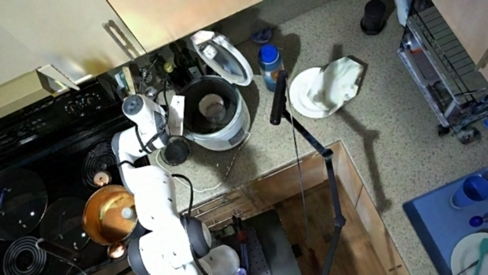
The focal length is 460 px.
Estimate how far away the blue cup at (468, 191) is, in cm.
153.9
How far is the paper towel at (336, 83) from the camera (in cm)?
193.9
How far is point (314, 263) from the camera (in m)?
2.623
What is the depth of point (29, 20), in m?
1.158
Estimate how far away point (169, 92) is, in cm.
208.7
